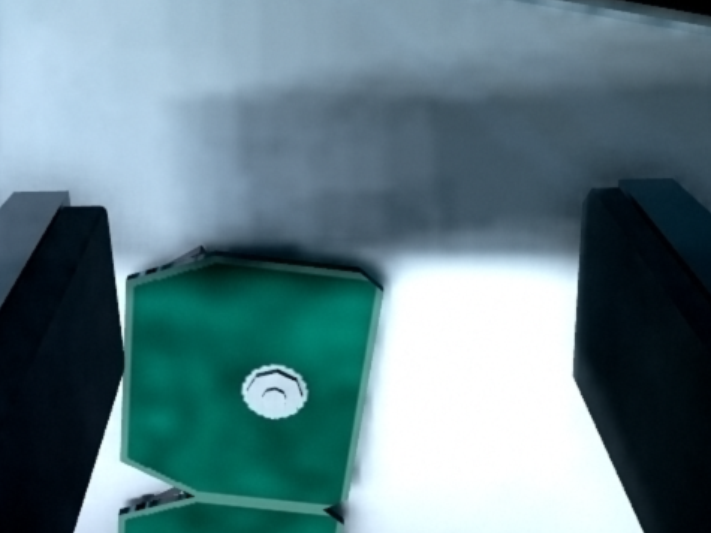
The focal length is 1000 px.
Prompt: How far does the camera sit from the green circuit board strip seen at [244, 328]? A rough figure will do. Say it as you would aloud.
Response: Ten centimetres

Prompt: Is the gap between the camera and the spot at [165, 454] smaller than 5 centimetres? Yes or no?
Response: No

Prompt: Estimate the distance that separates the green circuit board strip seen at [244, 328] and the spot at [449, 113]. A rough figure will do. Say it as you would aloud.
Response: Three centimetres

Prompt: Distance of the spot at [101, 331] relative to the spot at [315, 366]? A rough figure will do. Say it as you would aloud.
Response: Three centimetres

